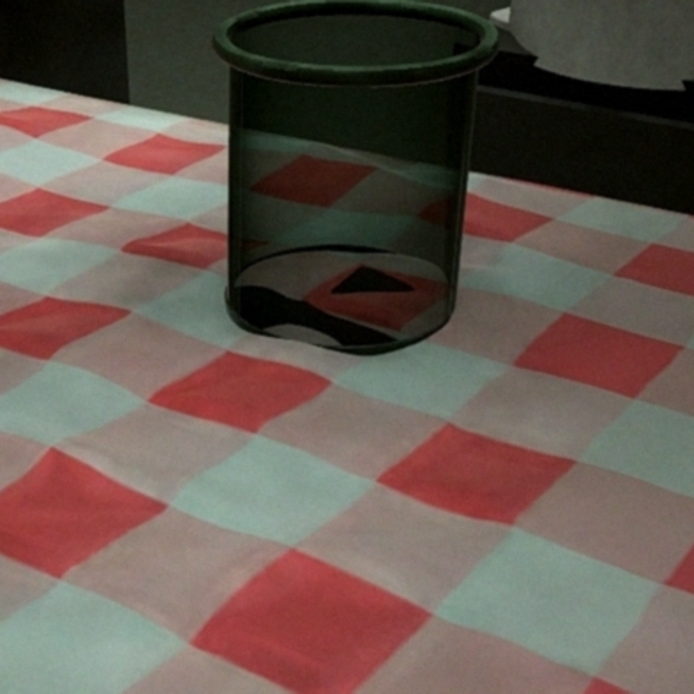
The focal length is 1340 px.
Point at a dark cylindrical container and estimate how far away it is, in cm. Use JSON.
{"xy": [365, 174], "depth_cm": 40.4}
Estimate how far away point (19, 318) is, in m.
0.46
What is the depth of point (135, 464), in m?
0.37
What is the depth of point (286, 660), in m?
0.30
